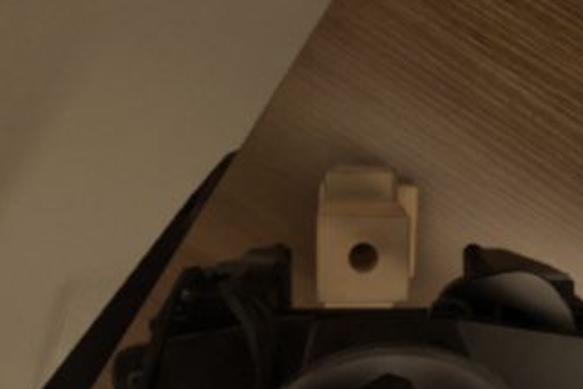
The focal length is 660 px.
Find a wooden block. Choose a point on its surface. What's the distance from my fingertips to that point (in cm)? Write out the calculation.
Where the fingertips would meet: pixel (376, 284), depth ≈ 19.1 cm
Wooden block: pixel (381, 228), depth ≈ 21.7 cm
Forward = object depth - fingertip depth = 21.7 - 19.1 = 2.6 cm
Right of the fingertips ≈ 0.2 cm
Down from the fingertips ≈ -1.3 cm
Total distance = √(forward² + right² + down²) = √(2.6² + 0.2² + (-1.3)²) = 2.9 cm
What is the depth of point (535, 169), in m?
0.317
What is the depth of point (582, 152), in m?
0.317
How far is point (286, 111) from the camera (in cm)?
31.5
